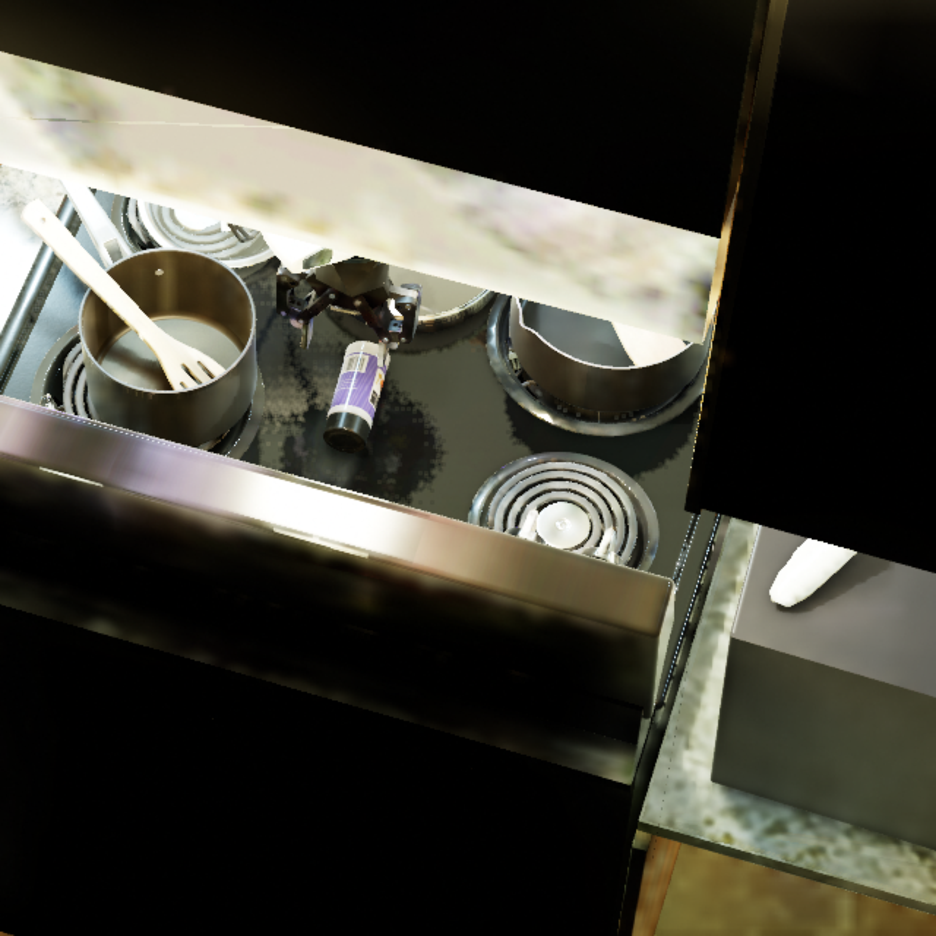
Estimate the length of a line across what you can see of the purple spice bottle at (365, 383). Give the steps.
Physical size ≈ 4.4 cm
Opposite edges: (339, 376), (381, 388)
Size in pixels = √((381 − 339)² + (388 − 376)²) = 44 px
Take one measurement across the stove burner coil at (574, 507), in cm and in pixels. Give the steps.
Physical size ≈ 14.2 cm
Opposite edges: (500, 487), (637, 524)
Size in pixels = √((637 − 500)² + (524 − 487)²) = 142 px
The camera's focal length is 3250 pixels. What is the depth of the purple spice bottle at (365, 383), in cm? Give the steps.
Distance = focal length × physical size ÷ size in pixels = 3250 × 4.4 ÷ 44 = 325.0 cm
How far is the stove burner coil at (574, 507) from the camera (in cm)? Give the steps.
Distance = focal length × physical size ÷ size in pixels = 3250 × 14.2 ÷ 142 = 325.0 cm
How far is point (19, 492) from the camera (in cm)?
296.7
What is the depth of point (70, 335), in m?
3.333
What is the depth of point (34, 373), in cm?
331.1
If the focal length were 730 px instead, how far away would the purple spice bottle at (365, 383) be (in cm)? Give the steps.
Distance = focal length × physical size ÷ size in pixels = 730 × 4.4 ÷ 44 = 73.0 cm
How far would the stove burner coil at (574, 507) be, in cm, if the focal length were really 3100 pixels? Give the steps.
Distance = focal length × physical size ÷ size in pixels = 3100 × 14.2 ÷ 142 = 310.0 cm
